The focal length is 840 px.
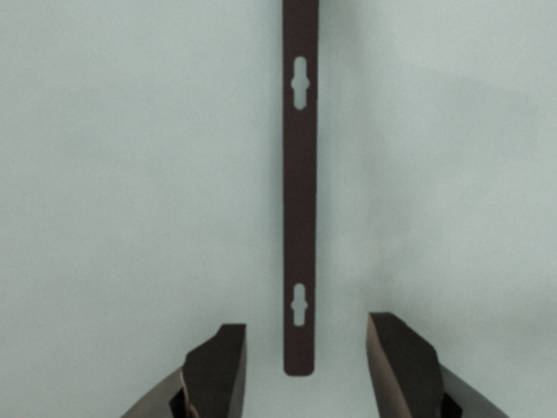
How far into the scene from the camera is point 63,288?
0.514ft

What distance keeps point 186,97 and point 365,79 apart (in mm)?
30

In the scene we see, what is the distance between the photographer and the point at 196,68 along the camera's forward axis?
0.454 ft

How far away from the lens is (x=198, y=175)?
0.147 meters

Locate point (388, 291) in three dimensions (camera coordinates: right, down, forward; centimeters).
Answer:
(2.1, 1.5, 15.7)

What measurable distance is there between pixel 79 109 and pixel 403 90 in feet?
0.179

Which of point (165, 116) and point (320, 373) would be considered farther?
point (320, 373)

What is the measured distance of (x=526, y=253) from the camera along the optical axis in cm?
15.4

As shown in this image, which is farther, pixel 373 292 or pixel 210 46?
pixel 373 292

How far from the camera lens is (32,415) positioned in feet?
0.557

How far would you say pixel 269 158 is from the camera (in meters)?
0.145

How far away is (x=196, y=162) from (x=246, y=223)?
0.015 m

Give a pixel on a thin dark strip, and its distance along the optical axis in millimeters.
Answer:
(296,232), 143 millimeters

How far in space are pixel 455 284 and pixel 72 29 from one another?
0.081m

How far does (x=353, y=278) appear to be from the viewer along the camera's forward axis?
15.6cm

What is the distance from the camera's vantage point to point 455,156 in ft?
0.477

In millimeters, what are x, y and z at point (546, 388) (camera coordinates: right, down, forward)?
(53, 36, 167)

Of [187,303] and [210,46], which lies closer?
[210,46]
